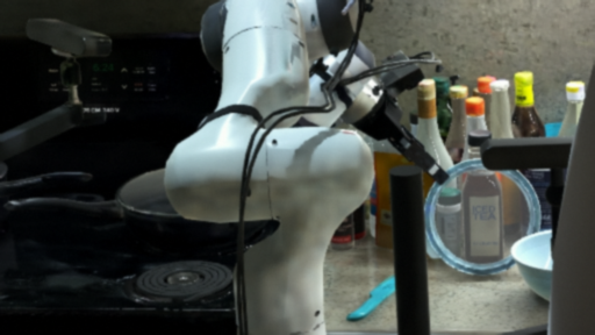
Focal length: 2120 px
range to the tall bottle at <501, 129> (meters) = 3.54
the tall bottle at <501, 129>–the black pan at <201, 232> distance (meters) = 0.54
point <138, 314> or point <259, 99> in front = point <259, 99>
camera range to the black pan at <201, 232> (meters) = 3.42
